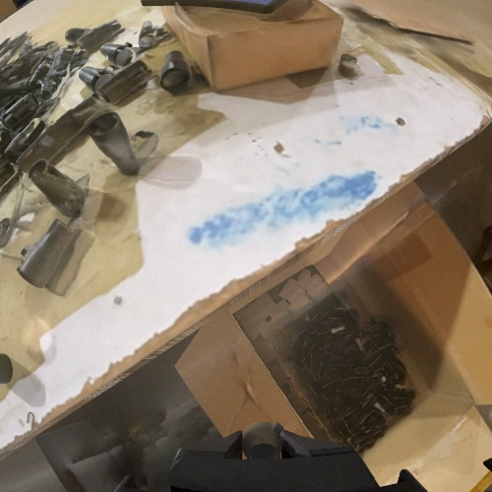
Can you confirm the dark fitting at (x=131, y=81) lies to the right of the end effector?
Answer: no
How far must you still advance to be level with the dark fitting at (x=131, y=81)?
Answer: 29 millimetres
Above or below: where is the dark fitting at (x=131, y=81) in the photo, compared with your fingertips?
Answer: above
